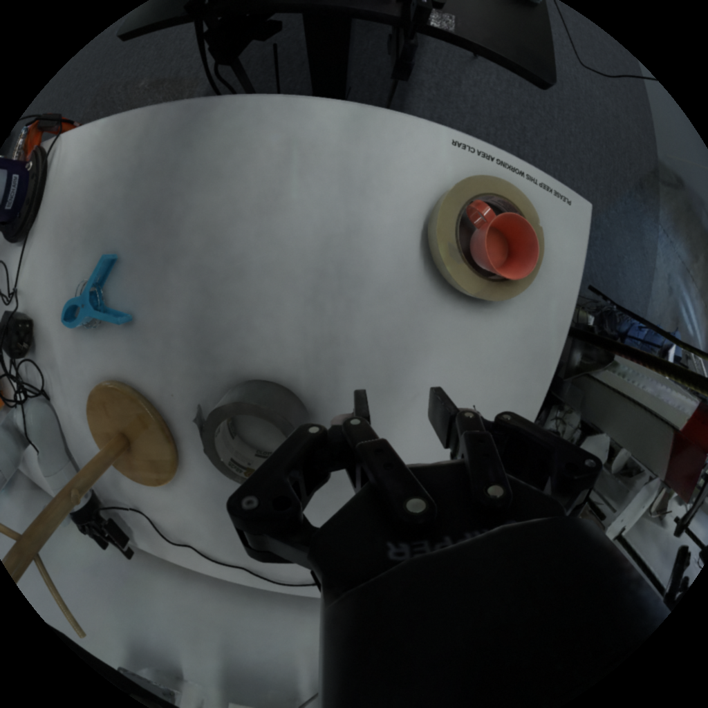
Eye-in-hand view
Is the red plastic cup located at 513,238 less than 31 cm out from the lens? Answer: Yes.
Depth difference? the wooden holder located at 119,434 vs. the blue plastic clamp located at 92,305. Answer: 4.2 cm.
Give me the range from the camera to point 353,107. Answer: 19.2 cm.
